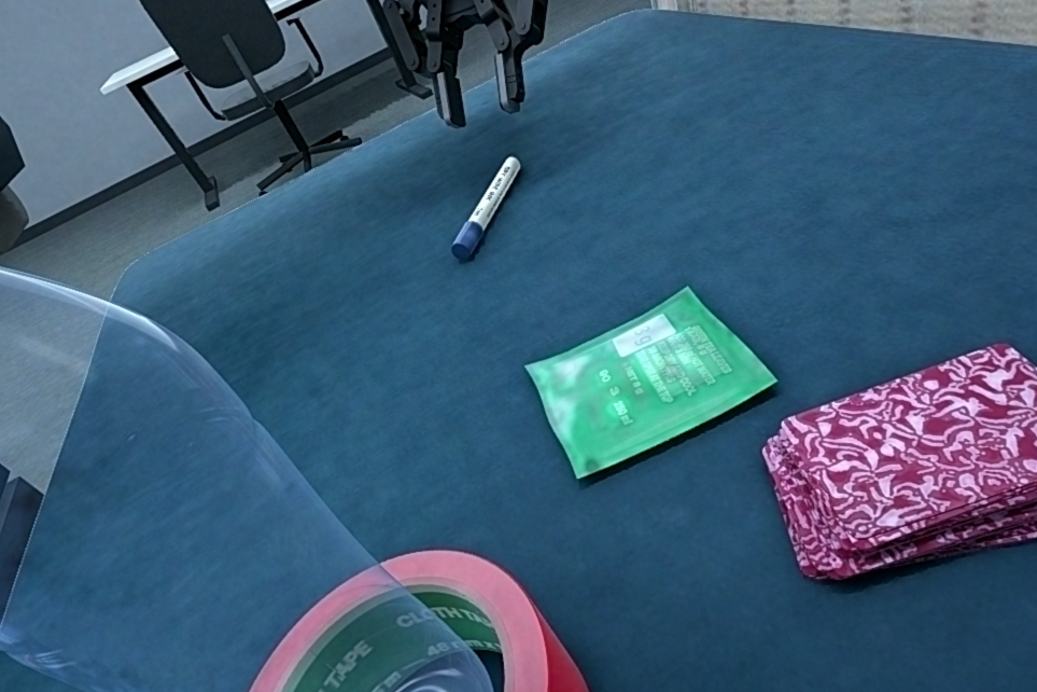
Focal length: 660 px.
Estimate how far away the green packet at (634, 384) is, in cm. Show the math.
Real size ≈ 9.6 cm
Edges: (551, 425), (735, 335)
Apparent size = √((735 - 551)² + (425 - 335)²) = 205 px
Distance = focal length × real size / apparent size = 660 × 9.6 / 205 = 30.9 cm
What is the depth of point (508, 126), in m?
0.67
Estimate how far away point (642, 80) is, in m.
0.63
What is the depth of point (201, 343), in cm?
52.8
